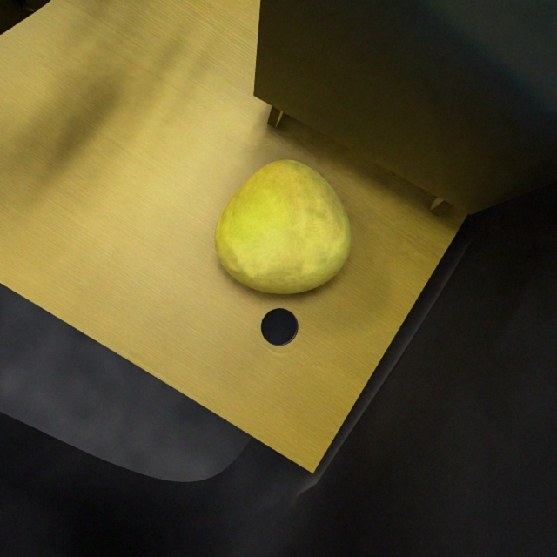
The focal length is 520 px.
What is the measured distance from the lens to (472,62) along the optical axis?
37.8 centimetres

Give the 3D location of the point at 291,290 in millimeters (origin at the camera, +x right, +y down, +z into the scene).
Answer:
(16, 15, 663)

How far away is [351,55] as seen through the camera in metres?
0.45

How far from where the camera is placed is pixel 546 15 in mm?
306

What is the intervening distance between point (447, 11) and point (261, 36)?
203mm

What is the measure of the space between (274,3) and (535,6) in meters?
0.21

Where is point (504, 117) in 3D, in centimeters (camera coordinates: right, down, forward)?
(18.4, -13.1, 42.2)

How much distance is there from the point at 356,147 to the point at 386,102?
0.14 metres

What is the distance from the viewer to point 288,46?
48.5cm

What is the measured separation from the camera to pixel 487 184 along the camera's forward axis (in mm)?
549

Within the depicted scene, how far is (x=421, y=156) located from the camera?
562 mm

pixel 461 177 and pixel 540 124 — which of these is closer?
pixel 540 124

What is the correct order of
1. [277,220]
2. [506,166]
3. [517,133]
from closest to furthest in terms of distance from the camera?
[517,133]
[506,166]
[277,220]

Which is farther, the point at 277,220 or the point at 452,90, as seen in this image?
the point at 277,220

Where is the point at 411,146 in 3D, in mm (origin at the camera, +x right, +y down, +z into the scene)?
(142, -141, 553)

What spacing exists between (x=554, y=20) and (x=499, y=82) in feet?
0.25

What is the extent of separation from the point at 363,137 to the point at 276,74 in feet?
0.40

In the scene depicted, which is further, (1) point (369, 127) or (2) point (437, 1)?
(1) point (369, 127)

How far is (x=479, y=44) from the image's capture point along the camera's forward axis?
1.171 ft

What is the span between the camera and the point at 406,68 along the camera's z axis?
0.42 meters

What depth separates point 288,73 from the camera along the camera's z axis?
1.756 ft

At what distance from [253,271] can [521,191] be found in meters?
0.31

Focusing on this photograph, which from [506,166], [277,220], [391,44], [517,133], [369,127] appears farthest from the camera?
[277,220]
